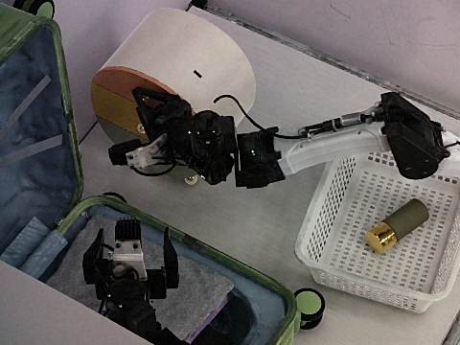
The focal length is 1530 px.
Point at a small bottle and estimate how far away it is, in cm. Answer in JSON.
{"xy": [381, 231], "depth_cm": 258.5}
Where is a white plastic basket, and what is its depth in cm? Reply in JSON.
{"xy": [446, 188], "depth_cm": 270.1}
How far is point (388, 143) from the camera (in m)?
2.35
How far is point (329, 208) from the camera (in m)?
2.60
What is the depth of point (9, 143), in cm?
247.5
